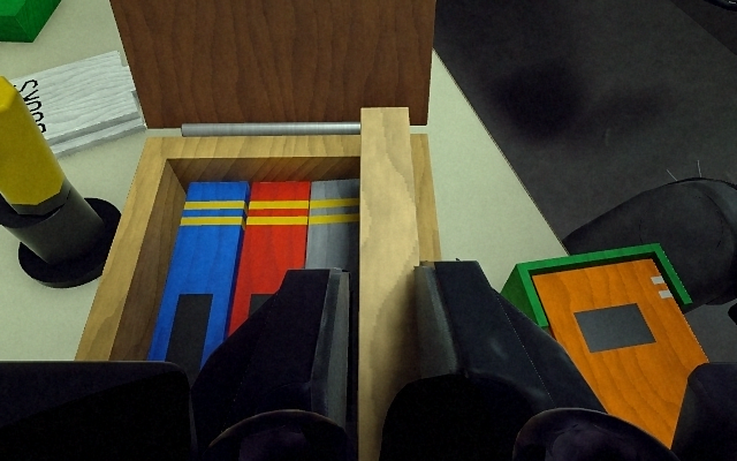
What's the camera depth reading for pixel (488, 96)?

1388 millimetres, roughly.

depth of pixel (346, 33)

It's roughly 112 millimetres from the lens.

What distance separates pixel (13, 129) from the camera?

Maybe 144 millimetres.

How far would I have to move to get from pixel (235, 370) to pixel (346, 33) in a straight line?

Just about 87 millimetres.

